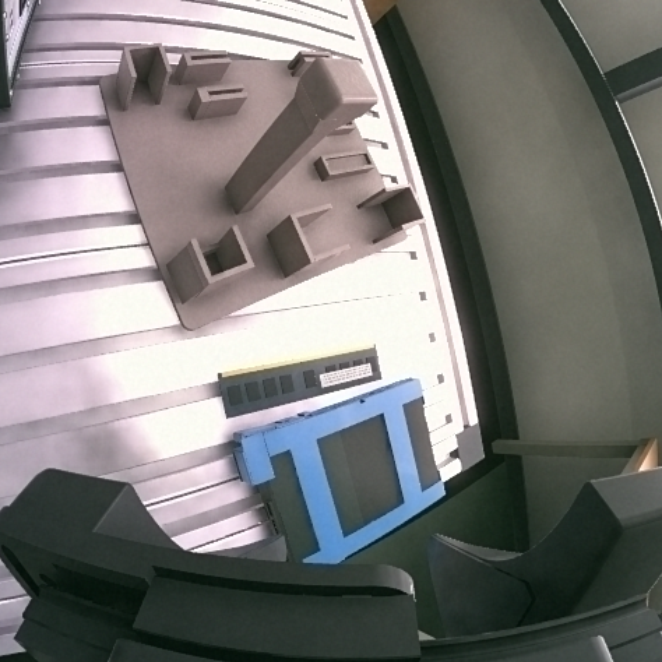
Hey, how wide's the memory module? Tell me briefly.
About 2.9cm.

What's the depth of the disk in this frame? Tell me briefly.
The camera is 26.2cm from the disk.

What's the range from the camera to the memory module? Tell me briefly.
Around 28.2cm.

